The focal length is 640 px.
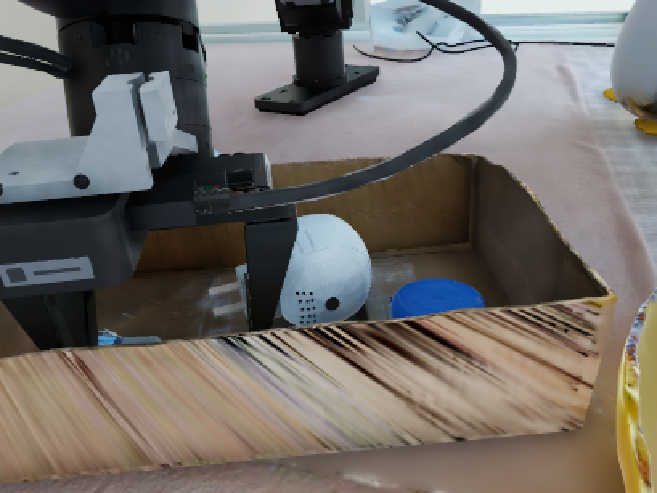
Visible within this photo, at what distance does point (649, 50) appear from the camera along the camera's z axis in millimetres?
568

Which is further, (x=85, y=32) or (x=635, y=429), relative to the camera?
(x=85, y=32)

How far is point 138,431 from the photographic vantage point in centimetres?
24.9

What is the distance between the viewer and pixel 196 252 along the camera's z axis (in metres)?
0.401

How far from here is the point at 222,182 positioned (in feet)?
0.786

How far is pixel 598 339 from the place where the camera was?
0.800ft

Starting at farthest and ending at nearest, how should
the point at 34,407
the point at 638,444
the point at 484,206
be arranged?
the point at 484,206 > the point at 34,407 > the point at 638,444

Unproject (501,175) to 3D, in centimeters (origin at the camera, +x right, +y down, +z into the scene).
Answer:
(9.6, -3.9, 35.2)

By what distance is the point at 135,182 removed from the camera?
7.10 inches

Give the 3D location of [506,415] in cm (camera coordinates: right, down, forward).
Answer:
(7.3, 6.9, 25.8)

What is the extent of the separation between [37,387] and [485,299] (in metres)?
0.229

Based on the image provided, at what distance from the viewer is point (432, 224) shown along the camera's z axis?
0.407m

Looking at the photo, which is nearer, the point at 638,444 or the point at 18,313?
the point at 638,444

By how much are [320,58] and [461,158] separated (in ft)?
1.382

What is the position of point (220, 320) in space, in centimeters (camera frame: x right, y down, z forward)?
(-5.9, 4.1, 35.3)

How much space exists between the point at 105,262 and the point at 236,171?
0.075m

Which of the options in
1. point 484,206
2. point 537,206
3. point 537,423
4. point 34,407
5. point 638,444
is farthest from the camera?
point 484,206

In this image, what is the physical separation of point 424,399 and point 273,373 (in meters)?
0.061

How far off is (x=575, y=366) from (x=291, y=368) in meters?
0.111

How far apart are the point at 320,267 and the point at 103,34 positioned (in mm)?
141

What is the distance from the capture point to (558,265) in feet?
0.908

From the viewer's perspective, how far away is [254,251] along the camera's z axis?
24.5 centimetres
